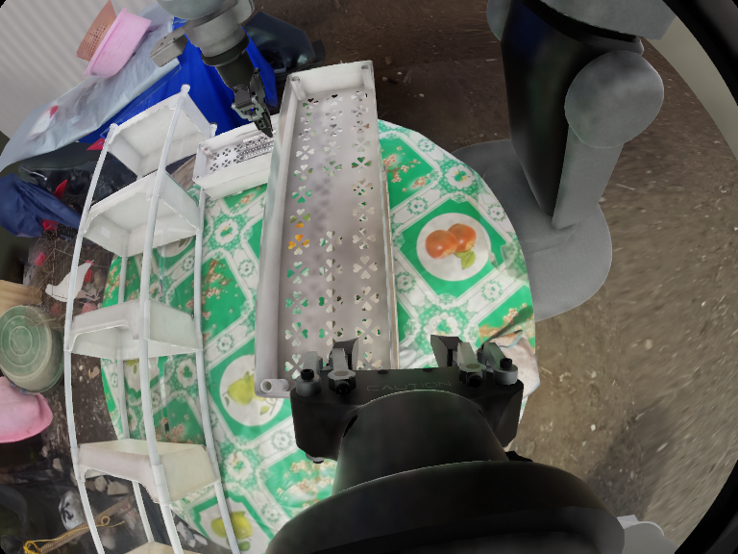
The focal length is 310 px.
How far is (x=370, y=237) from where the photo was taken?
19.26 inches

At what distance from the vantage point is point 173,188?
45.7cm

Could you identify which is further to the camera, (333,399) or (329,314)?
(329,314)

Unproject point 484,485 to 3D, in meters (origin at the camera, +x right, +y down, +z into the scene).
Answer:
(0.015, 0.027, 0.032)

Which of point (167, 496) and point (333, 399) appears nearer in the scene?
point (333, 399)

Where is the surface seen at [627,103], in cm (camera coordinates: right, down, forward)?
(27.7, -18.6, 22.0)

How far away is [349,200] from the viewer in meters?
0.280

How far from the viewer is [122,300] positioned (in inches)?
20.27

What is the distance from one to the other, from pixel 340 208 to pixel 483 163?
0.692 metres

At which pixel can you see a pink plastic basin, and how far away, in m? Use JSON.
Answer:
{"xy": [118, 47], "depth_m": 0.583}

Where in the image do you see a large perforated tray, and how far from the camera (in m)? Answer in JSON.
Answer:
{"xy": [269, 368], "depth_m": 0.228}

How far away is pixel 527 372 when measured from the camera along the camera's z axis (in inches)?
15.51

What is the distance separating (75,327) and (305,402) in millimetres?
545

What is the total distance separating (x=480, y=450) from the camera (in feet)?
0.185

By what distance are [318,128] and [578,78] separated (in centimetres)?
29.6

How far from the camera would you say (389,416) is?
0.074m

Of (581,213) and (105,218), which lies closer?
(105,218)

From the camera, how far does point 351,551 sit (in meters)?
0.028

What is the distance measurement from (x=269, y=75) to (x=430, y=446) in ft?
4.961
